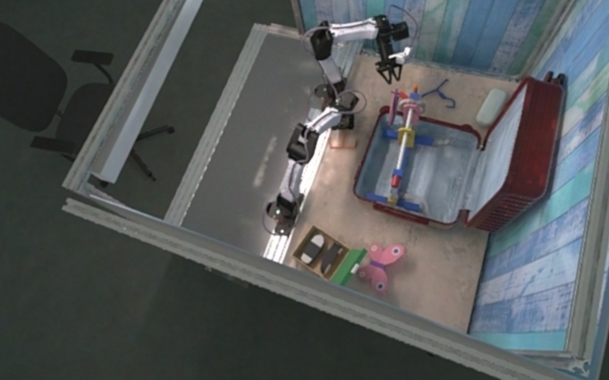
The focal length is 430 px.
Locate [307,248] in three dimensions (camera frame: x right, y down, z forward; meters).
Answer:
(0.005, 0.233, 1.728)

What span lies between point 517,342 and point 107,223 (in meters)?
1.039

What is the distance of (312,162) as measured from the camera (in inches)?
75.53

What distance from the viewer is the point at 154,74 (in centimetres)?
101.8

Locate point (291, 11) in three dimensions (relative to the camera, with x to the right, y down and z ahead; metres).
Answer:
(-0.103, -1.355, 3.178)

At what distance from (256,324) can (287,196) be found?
3.573 feet

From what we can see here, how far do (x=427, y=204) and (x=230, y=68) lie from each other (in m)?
1.928

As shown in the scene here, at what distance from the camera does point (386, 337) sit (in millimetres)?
2350

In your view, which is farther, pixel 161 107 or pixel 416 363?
pixel 161 107

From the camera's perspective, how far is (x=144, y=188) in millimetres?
2845

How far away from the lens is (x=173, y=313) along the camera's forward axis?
253.8cm

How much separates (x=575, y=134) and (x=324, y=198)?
940mm

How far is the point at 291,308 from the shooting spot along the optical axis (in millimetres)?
2461

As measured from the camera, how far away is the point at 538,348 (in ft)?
3.217

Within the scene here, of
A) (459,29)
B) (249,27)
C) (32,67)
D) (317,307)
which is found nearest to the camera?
(317,307)

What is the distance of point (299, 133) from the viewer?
5.014 ft

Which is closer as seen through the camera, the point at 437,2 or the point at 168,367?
the point at 437,2

